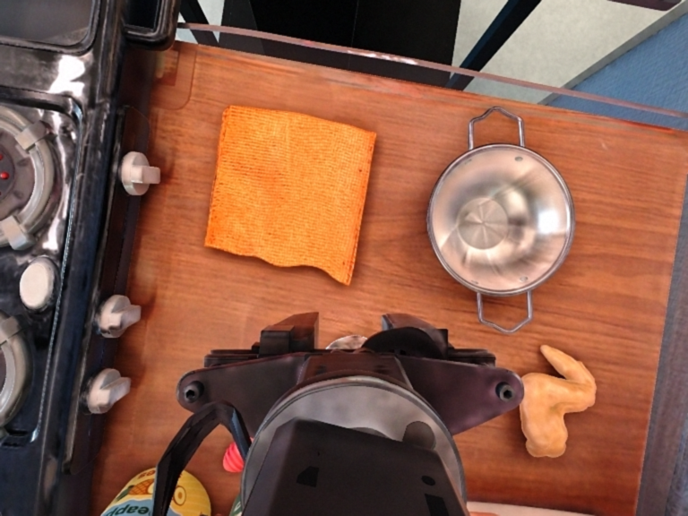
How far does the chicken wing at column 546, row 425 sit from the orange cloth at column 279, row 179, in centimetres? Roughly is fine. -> 25 cm
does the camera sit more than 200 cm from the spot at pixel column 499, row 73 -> No
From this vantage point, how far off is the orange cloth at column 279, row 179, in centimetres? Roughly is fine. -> 26 cm
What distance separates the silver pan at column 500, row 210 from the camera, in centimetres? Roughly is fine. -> 27 cm
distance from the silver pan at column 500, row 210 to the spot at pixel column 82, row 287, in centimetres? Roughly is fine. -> 28 cm
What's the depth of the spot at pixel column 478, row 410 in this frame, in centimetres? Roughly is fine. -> 11 cm
